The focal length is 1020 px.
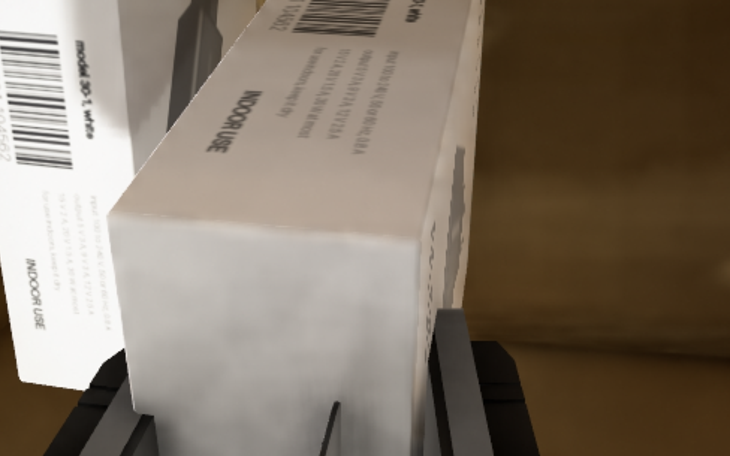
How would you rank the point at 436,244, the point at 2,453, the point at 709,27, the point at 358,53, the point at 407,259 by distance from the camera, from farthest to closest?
the point at 2,453
the point at 709,27
the point at 358,53
the point at 436,244
the point at 407,259

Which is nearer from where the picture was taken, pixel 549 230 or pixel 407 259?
pixel 407 259

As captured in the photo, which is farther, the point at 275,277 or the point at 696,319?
the point at 696,319

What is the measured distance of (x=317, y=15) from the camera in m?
0.179

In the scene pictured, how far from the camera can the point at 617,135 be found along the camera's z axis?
0.998 feet

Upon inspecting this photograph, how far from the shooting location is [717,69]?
29.0 cm

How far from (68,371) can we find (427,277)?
15.7 cm

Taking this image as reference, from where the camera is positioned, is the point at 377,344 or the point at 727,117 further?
the point at 727,117

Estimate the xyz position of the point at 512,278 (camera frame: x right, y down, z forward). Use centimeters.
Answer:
(4.8, 1.6, 33.3)

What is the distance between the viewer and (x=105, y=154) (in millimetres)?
227

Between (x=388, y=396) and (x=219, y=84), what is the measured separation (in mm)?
55

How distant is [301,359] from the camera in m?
0.126

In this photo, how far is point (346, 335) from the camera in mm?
123

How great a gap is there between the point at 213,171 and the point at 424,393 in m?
0.044

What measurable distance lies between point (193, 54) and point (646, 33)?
0.127 meters

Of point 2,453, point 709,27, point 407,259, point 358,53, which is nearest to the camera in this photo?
point 407,259

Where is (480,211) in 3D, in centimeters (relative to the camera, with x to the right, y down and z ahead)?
(3.7, -0.5, 32.4)

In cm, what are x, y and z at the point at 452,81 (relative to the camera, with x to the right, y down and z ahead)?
(1.3, -2.2, 15.4)

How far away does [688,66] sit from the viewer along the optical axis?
29.1cm

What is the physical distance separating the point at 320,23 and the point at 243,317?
6.9cm

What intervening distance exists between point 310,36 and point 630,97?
15.5 centimetres

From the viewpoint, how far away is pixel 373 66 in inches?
6.24

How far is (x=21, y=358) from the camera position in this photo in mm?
260
